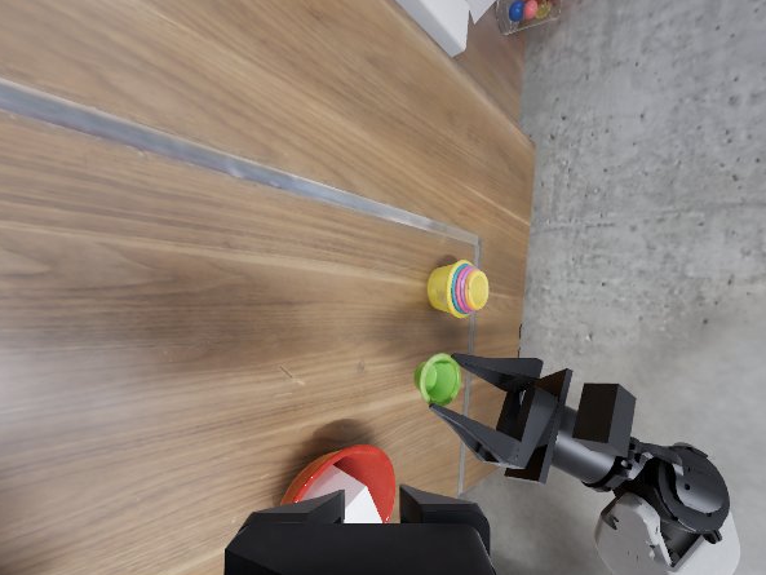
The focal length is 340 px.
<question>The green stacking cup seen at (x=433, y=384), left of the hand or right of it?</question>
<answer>Right.</answer>
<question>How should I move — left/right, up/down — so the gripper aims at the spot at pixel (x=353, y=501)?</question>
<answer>Left 2.6 cm and down 9.5 cm.</answer>
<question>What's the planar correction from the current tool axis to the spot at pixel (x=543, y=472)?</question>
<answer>Right 13.3 cm and down 3.0 cm.</answer>
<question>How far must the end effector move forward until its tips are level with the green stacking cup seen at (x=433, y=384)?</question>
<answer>About 17.8 cm.</answer>
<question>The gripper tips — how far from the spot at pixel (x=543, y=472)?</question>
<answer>About 16.9 cm.</answer>
